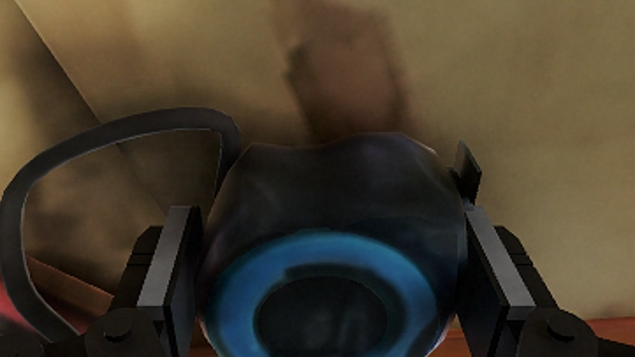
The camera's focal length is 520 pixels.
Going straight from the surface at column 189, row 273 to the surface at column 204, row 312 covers 0.4 inches.
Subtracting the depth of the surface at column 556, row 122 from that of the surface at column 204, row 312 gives -0.8 inches.
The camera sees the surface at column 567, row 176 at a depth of 5.9 inches.
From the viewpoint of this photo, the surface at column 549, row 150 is 5.7 inches away.
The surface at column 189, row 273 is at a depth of 4.6 inches.
